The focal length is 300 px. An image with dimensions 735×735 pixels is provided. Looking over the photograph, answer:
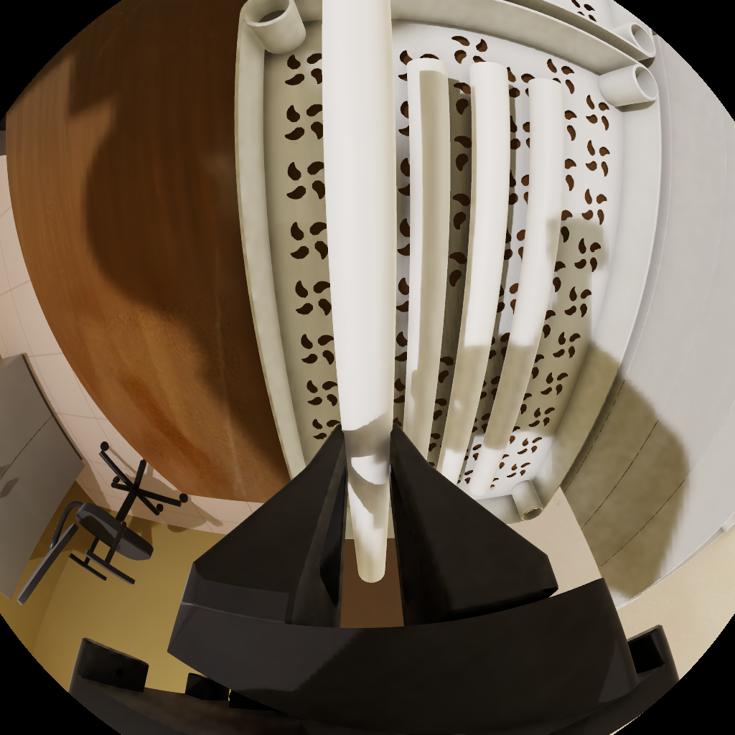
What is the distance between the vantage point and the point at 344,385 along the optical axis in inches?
3.38

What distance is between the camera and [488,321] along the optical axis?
136mm

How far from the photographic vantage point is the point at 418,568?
0.079m

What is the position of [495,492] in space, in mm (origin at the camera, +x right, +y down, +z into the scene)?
(114, 111, 239)

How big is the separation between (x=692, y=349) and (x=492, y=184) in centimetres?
12.5

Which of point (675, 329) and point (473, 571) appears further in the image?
point (675, 329)

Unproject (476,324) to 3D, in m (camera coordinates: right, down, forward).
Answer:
(0.052, -0.020, 0.138)

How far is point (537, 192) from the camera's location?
107 millimetres

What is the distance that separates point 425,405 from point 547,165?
5.36 inches

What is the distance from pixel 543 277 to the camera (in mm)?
124

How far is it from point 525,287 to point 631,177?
0.101 metres

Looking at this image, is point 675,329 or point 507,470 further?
point 507,470

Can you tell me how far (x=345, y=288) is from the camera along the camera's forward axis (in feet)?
0.231

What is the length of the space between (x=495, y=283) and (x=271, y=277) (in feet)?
0.349

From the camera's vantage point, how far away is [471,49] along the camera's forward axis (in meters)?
0.081

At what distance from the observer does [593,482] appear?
0.521 ft

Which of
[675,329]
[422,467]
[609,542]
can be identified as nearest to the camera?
[422,467]
